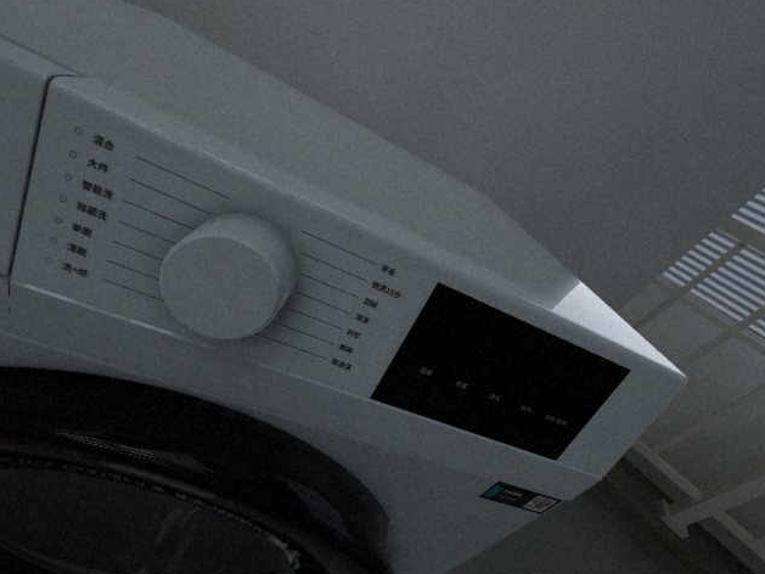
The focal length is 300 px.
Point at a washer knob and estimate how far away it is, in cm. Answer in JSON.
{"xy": [242, 290], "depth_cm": 12.2}
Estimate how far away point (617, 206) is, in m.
0.74
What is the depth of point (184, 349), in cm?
16.1
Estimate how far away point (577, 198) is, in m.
0.73
